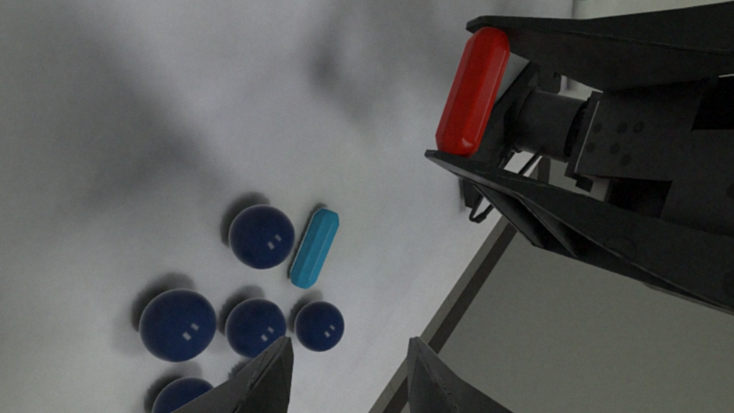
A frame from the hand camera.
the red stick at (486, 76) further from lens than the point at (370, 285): no
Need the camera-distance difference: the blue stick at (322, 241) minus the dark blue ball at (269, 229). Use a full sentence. Relative to the dark blue ball at (269, 229), the blue stick at (322, 241) is further back by 0.060 meters.
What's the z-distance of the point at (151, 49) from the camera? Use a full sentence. The point at (151, 49) sits 0.189 meters from the camera.
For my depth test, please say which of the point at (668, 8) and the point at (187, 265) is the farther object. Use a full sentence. Checking the point at (668, 8) against the point at (187, 265), the farther from the camera turns out to be the point at (668, 8).
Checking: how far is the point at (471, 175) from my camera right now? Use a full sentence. The point at (471, 175) has a depth from the camera of 0.190 meters.
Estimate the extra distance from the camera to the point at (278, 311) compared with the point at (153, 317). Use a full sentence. Along the viewing axis, the point at (278, 311) lies beyond the point at (153, 317) by 0.057 meters.
